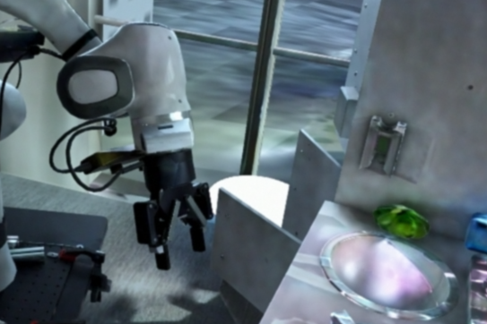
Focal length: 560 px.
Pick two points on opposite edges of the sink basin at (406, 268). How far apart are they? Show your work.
Physical span ≈ 16.8 cm
Edges: (320, 252), (460, 298)
Apparent span = √((460 - 320)² + (298 - 252)²) = 147 px
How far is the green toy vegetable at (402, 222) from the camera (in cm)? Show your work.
Physical span ≈ 7.5 cm
Edges: (374, 210), (427, 233)
Apparent span = √((427 - 374)² + (233 - 210)²) = 58 px
Depth = focal length · physical span / apparent span = 560 · 7.5 / 58 = 72.4 cm
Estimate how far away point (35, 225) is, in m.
1.362
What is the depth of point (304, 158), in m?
1.269
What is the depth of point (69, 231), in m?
1.359
